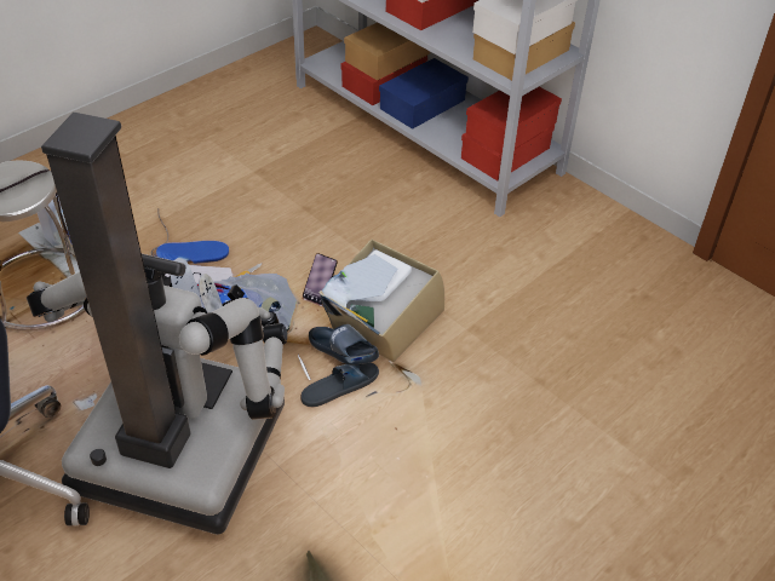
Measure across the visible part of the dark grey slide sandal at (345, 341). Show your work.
Actual span: about 11.7 cm
Opposite edges: (336, 359), (353, 326)
Span in pixels = sqrt((353 - 336)^2 + (359 - 326)^2) = 37 px
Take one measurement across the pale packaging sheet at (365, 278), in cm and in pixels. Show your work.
Actual span: about 16.5 cm
Opposite edges: (350, 265), (386, 297)
Span in pixels = sqrt((386 - 350)^2 + (297 - 265)^2) = 48 px
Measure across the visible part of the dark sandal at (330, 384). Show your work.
Actual span: about 27.1 cm
Opposite edges: (300, 398), (376, 365)
Span in pixels = sqrt((376 - 300)^2 + (398 - 365)^2) = 83 px
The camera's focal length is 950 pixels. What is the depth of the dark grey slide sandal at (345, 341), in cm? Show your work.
Depth = focal length * actual span / span in pixels = 950 * 11.7 / 37 = 300.4 cm
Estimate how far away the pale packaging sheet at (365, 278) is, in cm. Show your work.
Depth = focal length * actual span / span in pixels = 950 * 16.5 / 48 = 326.6 cm
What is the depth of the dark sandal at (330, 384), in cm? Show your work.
Depth = focal length * actual span / span in pixels = 950 * 27.1 / 83 = 310.2 cm
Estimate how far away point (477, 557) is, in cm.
260.8
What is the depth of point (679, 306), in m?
3.31
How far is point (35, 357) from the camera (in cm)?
307.3
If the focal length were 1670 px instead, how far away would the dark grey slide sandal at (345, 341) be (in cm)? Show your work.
Depth = focal length * actual span / span in pixels = 1670 * 11.7 / 37 = 528.1 cm
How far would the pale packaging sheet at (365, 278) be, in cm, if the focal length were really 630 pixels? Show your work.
Depth = focal length * actual span / span in pixels = 630 * 16.5 / 48 = 216.6 cm
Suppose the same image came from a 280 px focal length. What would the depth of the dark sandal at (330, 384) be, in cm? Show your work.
Depth = focal length * actual span / span in pixels = 280 * 27.1 / 83 = 91.4 cm
